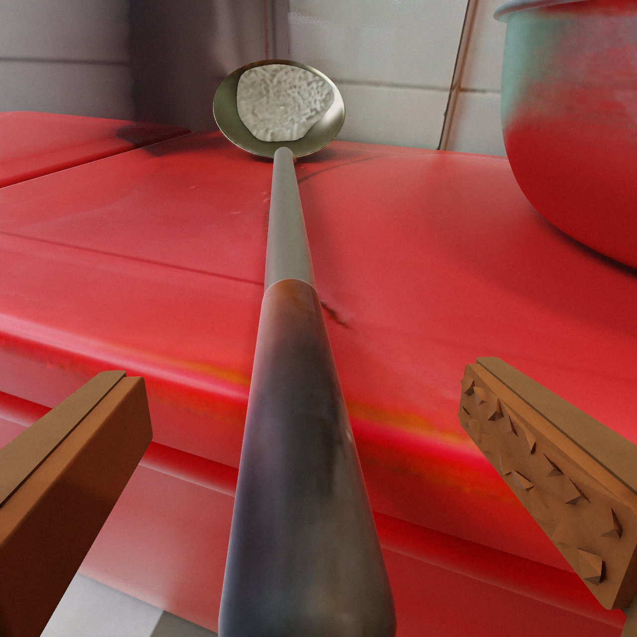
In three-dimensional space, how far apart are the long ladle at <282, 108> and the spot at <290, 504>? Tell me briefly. Straight line: 18.9 inches.
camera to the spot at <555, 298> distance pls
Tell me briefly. About 7.6 inches from the camera.
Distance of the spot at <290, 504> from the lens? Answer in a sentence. That's 2.7 inches.
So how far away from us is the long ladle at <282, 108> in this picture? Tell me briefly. Roughly 17.7 inches from the viewpoint.
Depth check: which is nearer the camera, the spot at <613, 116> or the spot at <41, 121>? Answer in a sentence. The closer one is the spot at <613, 116>.
